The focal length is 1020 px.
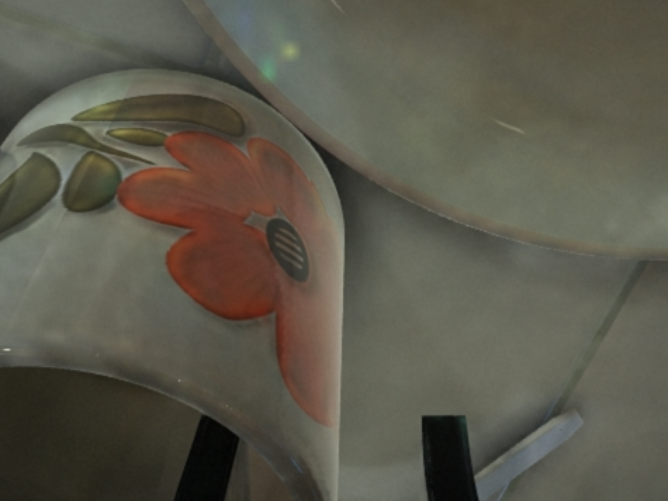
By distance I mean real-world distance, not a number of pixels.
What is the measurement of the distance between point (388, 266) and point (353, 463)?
2.52 inches

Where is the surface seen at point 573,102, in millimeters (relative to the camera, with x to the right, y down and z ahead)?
(50, -31, 210)

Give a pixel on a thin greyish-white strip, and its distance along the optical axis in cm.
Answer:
(529,453), 26.5 cm

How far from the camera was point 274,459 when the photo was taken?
5.64 inches

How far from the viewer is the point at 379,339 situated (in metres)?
0.257

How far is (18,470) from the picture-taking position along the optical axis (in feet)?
0.699

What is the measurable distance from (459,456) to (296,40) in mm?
85

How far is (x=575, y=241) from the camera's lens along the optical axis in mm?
203

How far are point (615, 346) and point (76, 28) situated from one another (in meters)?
0.150

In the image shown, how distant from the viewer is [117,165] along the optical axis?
0.588 ft

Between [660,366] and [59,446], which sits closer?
[59,446]

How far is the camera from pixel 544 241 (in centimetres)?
20.3

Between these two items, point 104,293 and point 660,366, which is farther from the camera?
point 660,366

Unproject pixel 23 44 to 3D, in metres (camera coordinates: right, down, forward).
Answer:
(-0.066, -0.044, 0.218)

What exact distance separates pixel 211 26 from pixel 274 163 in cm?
3.4

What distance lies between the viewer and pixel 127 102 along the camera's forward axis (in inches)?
8.00

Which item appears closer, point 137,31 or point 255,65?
point 255,65

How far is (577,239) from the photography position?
0.667ft
